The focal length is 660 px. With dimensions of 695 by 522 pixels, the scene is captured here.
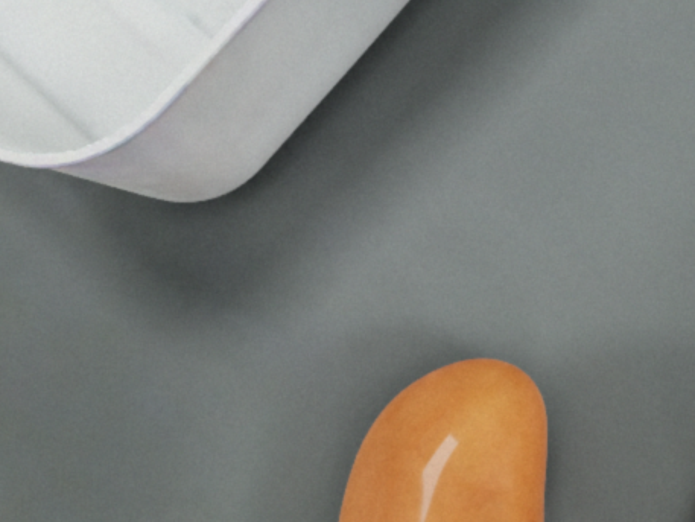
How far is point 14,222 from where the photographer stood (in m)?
0.271

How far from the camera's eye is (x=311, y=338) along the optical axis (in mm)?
245

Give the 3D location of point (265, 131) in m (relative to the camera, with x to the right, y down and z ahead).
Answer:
(-0.027, -0.042, 0.227)

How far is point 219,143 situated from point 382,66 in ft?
0.264

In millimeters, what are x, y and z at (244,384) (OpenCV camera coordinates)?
(-38, 47, 247)

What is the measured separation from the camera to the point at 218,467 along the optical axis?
0.244 metres

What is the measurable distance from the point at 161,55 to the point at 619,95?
17.2cm

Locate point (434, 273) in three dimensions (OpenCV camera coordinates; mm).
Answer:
(32, 5, 241)

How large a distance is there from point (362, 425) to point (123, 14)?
184mm

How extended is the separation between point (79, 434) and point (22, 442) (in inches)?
0.94

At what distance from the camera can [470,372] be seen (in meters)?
0.199

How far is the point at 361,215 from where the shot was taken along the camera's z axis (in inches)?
9.78

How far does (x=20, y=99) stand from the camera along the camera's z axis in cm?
23.6

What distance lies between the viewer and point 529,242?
9.33 inches

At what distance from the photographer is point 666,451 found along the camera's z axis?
21.9 centimetres

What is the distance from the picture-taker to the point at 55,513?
25.2cm

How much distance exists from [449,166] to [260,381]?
0.346 feet
